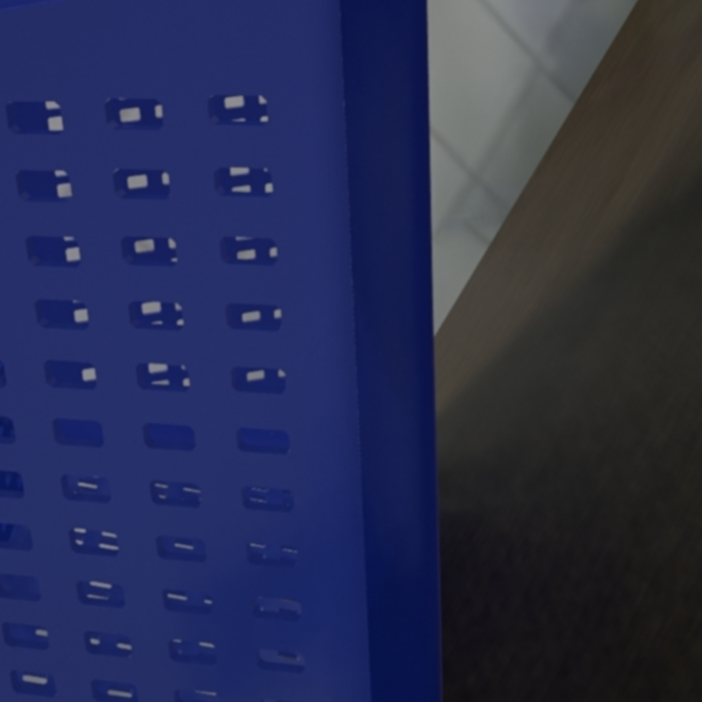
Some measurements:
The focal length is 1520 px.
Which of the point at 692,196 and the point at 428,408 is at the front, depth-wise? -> Comparing the point at 692,196 and the point at 428,408, the smaller distance from the camera belongs to the point at 428,408.
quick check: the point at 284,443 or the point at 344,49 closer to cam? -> Between the point at 284,443 and the point at 344,49, the lens is nearest to the point at 344,49.
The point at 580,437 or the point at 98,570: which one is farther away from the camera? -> In this photo, of the point at 580,437 and the point at 98,570, the more distant one is the point at 580,437.
